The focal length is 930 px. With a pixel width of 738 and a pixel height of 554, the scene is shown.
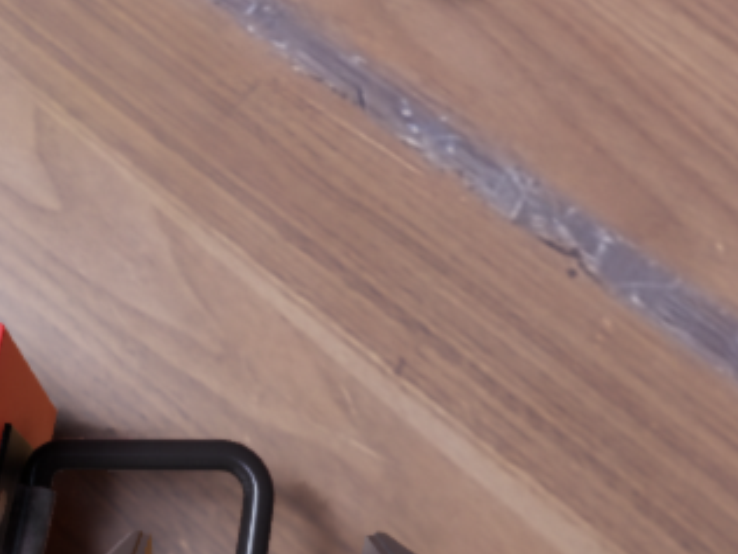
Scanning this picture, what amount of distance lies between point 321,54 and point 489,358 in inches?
4.67

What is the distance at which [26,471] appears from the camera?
0.693 ft

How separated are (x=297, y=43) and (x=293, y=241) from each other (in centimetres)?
7.5

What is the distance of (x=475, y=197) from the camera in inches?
12.32

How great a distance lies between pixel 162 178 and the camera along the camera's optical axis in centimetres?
29.9

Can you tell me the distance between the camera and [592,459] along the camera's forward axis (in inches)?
11.37

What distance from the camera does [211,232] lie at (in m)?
0.29

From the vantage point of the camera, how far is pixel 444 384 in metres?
0.29

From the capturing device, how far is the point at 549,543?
27.9cm

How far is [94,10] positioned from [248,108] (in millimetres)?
68

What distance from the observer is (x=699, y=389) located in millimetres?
301

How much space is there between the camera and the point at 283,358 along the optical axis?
0.28 metres

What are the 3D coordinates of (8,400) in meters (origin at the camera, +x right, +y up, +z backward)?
(-0.078, -0.027, -0.193)

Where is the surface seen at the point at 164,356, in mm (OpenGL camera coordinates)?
(-63, -24, -279)

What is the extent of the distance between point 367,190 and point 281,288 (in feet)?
0.15

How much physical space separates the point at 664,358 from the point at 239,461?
0.14 metres

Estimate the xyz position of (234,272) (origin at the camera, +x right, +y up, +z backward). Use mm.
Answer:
(-43, 1, -292)
